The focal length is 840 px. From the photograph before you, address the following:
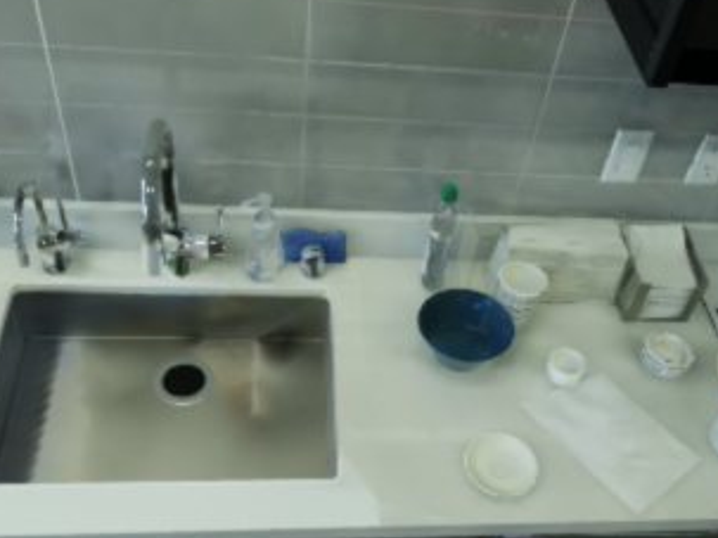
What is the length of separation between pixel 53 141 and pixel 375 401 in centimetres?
69.7

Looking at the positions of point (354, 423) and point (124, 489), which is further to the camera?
point (354, 423)

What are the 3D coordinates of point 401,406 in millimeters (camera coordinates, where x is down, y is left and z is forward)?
(236, -74, 1413)

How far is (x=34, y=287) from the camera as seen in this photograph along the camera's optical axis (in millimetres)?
1546

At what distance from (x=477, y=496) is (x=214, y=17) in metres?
0.843

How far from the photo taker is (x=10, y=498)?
1.236m

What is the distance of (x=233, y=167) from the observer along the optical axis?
4.977ft

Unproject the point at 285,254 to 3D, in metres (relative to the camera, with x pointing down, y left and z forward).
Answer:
(-0.024, 0.138, 1.620)

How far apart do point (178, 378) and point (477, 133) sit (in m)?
0.718

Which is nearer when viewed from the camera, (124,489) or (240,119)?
(124,489)

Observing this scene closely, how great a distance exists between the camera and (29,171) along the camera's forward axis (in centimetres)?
150.2

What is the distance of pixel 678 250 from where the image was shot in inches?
63.51

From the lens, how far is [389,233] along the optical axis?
5.329 ft

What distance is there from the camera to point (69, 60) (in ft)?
4.452

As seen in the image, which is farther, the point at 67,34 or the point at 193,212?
the point at 193,212

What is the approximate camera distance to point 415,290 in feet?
5.287

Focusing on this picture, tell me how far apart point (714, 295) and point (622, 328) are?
23.7 cm

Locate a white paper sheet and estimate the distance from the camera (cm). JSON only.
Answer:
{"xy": [579, 427], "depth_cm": 140.9}
